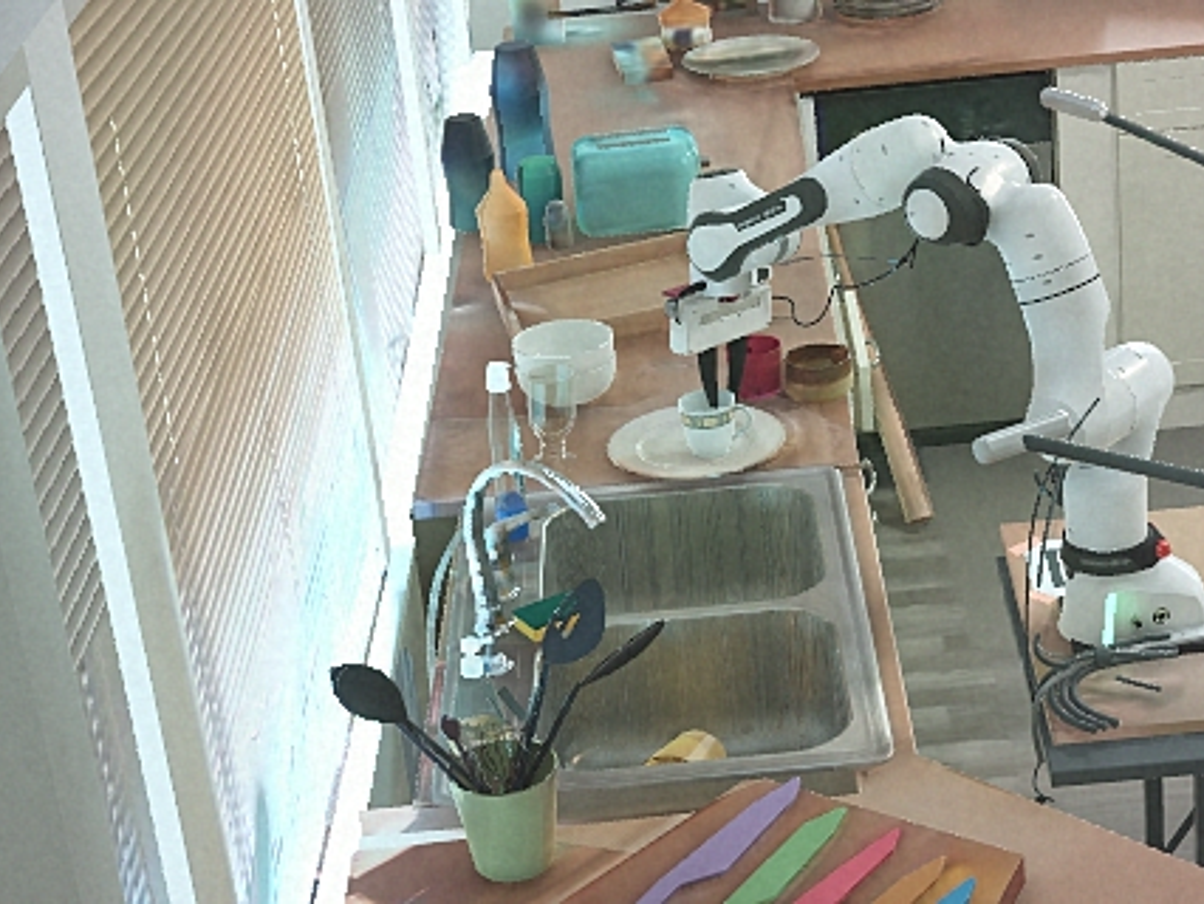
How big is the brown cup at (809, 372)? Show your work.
True span ≈ 10.6 cm
Edge pixels: (783, 372), (852, 372)
Span in pixels = 852 − 783 = 69 px
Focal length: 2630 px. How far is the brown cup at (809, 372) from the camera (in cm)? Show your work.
Distance from the camera = focal length × true span / span in pixels = 2630 × 10.6 / 69 = 404.0 cm
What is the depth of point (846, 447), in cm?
390.4
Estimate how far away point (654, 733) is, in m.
3.516
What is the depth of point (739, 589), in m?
3.872
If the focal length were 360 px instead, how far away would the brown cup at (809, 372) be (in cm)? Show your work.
Distance from the camera = focal length × true span / span in pixels = 360 × 10.6 / 69 = 55.3 cm
